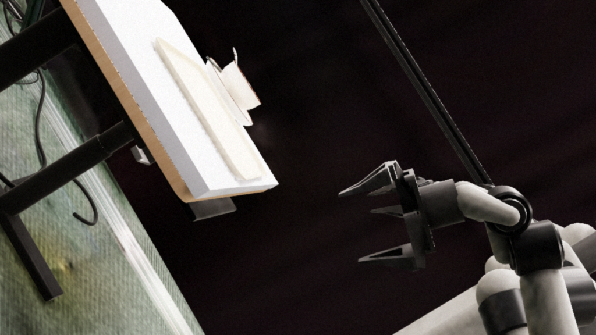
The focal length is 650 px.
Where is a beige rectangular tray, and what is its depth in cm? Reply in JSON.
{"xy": [195, 87], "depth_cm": 117.9}
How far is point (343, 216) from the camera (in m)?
2.327
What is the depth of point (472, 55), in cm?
224.7
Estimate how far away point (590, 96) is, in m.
2.197
